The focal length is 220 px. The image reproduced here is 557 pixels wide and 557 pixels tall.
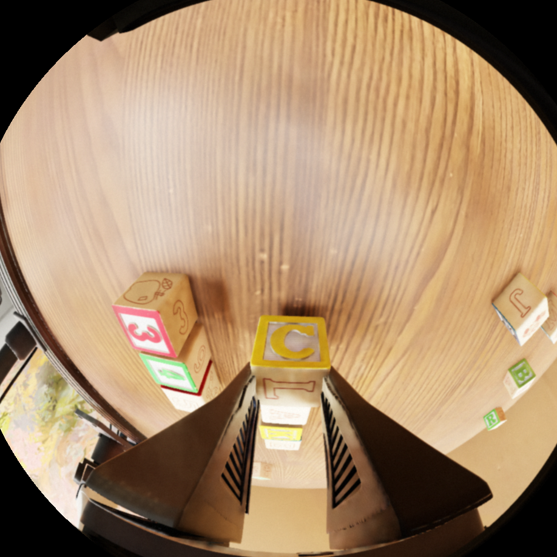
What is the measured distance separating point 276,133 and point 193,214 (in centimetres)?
4.8

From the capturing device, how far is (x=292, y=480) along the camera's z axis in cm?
42.0

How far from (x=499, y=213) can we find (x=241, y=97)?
132 millimetres

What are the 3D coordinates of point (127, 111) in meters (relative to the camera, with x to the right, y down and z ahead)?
(-0.069, -0.076, 0.064)

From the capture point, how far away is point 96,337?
149 millimetres

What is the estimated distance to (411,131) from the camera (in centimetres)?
6.3

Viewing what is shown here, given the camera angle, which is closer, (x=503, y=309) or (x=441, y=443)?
(x=503, y=309)

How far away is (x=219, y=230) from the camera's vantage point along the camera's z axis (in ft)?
0.30

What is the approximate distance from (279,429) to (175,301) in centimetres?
11.3

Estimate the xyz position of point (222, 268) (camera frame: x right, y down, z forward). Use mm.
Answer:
(-26, -5, 102)

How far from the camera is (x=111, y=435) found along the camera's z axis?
22.7 cm

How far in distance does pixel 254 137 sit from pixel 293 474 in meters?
0.57

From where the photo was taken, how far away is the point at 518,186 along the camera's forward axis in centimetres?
6.0

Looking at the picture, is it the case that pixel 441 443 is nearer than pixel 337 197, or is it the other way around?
pixel 337 197

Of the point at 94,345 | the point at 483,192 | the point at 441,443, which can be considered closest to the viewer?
the point at 483,192

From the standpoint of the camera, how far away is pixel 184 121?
0.225 ft

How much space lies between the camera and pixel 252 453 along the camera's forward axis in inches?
2.67

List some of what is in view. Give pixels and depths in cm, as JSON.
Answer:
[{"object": "wooden number block", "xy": [149, 314], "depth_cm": 8.1}, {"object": "wooden alphabet block", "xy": [290, 372], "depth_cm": 7.5}]
